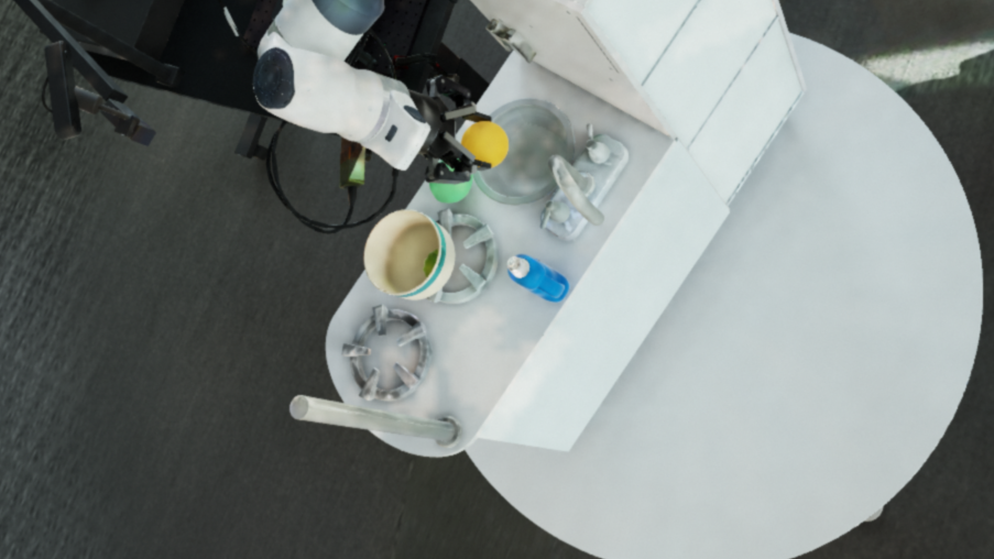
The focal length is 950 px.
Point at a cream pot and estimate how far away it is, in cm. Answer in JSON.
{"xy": [396, 242], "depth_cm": 140.4}
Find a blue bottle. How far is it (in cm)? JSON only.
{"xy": [554, 289], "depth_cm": 123.4}
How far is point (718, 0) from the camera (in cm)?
121.3
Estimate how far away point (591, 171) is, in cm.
131.8
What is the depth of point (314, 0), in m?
1.083
